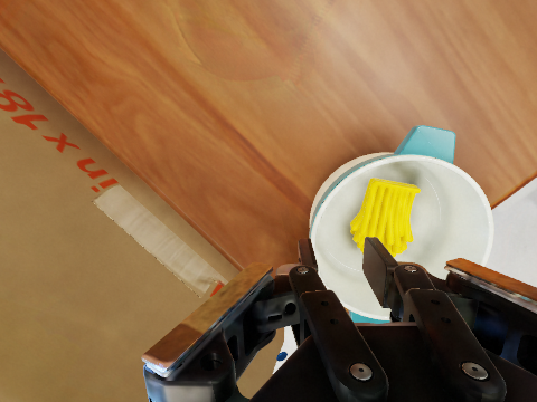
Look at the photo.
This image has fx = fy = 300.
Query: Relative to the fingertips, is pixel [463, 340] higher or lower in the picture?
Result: Lower.
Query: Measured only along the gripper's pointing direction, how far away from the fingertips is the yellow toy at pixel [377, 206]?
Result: 78 millimeters.
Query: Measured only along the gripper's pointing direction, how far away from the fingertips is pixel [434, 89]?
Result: 101 millimeters.
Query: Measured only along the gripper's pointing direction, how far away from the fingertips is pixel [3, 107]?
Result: 94 millimeters.
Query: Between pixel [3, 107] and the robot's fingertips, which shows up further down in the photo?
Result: The robot's fingertips.
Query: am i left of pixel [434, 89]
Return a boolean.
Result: True
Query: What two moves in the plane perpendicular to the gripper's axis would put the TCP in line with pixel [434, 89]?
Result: Right 87 millimeters, then up 95 millimeters.
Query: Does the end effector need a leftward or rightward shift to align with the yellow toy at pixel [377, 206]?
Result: Right.
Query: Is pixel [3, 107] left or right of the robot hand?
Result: Left.
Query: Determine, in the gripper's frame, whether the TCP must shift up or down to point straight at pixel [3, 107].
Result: Up.
